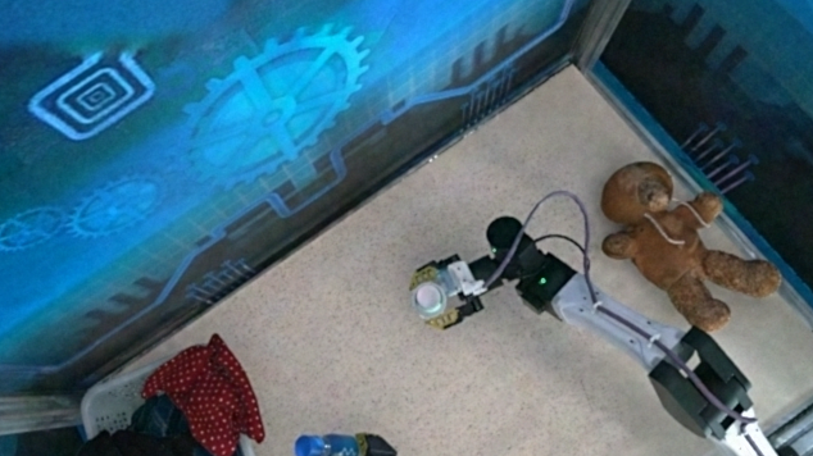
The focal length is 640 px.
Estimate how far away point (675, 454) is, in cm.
108.0
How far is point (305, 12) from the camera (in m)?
0.649
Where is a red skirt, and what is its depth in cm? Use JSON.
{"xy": [214, 379], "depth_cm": 105.8}
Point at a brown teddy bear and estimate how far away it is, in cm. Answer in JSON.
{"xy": [646, 194], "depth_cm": 108.7}
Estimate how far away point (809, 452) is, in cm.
105.9
